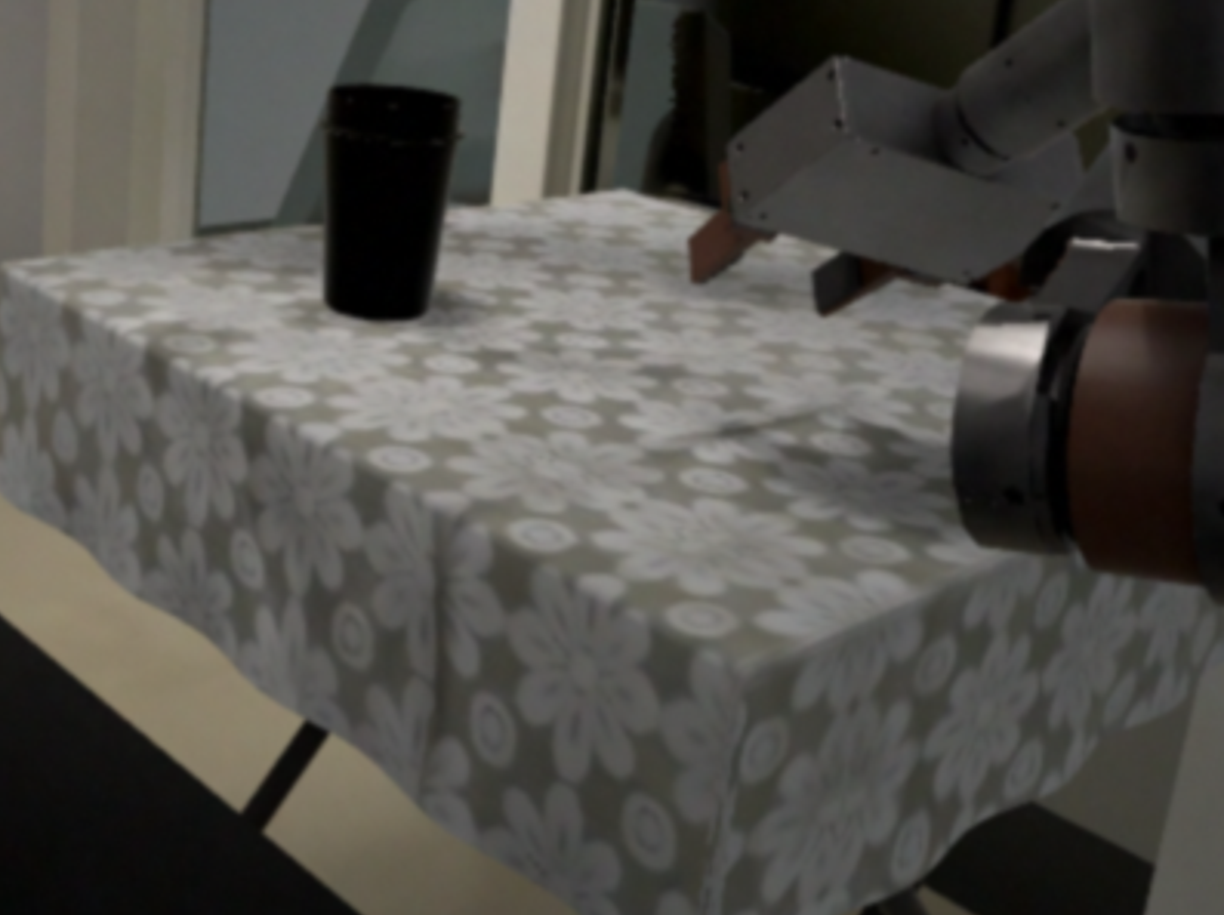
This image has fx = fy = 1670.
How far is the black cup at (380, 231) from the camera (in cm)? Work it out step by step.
Real size ≈ 15.1 cm
Edges: (372, 320), (395, 86)
Apparent size = √((395 - 372)² + (320 - 86)²) = 235 px
Depth = focal length × real size / apparent size = 1670 × 15.1 / 235 = 107.3 cm
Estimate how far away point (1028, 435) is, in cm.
40.6
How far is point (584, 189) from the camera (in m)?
1.85
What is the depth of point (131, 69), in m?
2.39
